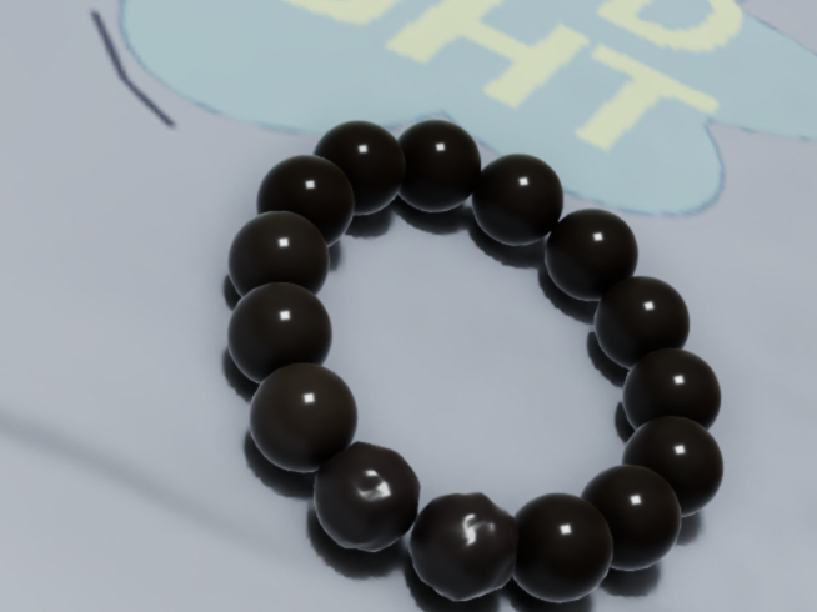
To grasp the large black bead bracelet, what opening width is needed? Answer: approx. 0.081 m
Guess how far the large black bead bracelet is from the lens. Answer: approx. 0.301 m
